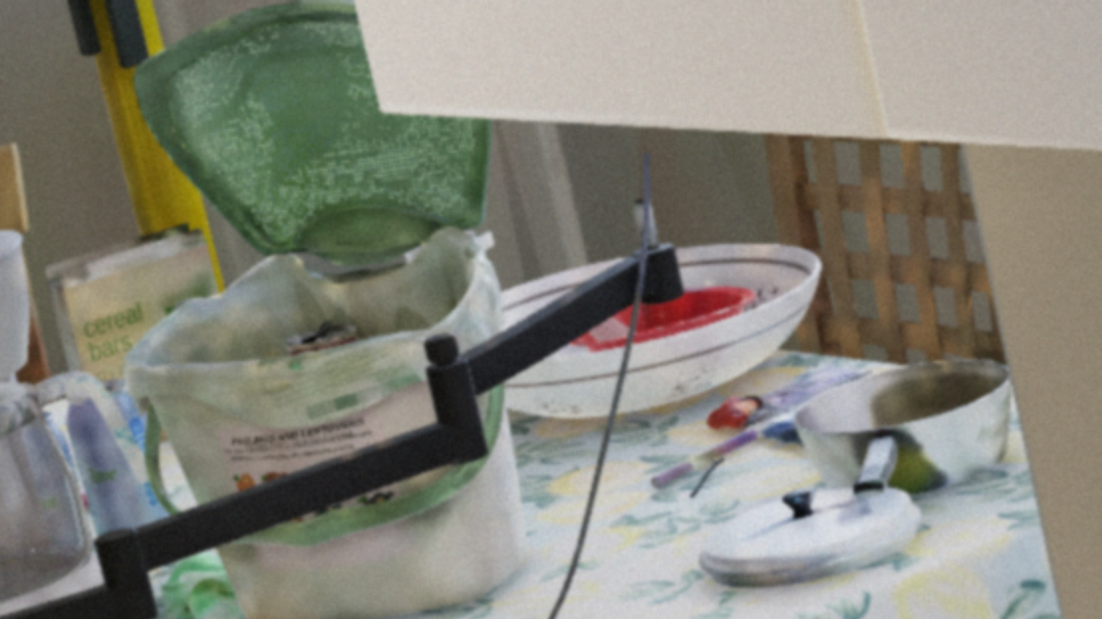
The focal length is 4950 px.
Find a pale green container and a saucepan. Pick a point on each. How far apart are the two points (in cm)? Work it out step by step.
Pale green container: at (197, 352), depth ~ 365.8 cm
Saucepan: at (900, 443), depth ~ 354.7 cm
Offset across the image ~ 51.4 cm
Depth offset = 365.8 - 354.7 = 11.1 cm
Total distance = sqrt(offset across the image**2 + depth offset**2) = sqrt(51.4**2 + 11.1**2) = 52.6 cm
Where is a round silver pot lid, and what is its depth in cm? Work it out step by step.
Position in the image: (777, 558)
Edge pixels: (699, 561), (916, 507)
Span in pixels = sqrt((916 - 699)**2 + (561 - 507)**2) = 224 px
Physical span ~ 15.7 cm
Distance = focal length * physical span / span in pixels = 4950 * 15.7 / 224 = 346.9 cm
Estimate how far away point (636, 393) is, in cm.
394.2
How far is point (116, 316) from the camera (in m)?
4.257
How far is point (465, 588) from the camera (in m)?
3.567
